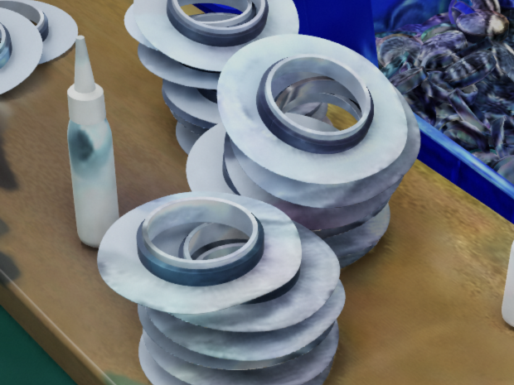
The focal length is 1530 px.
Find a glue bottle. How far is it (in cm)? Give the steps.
Location: (93, 180)
Edge pixels: (72, 184), (115, 180)
Span in the image = sqrt((115 - 72)^2 + (184 - 180)^2) = 43 px
Real span: about 2.6 cm
Depth = focal length * real span / span in the image = 1530 * 2.6 / 43 = 92.5 cm
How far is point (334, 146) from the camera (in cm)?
85.2
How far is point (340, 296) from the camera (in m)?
0.847
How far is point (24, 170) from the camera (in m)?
1.012
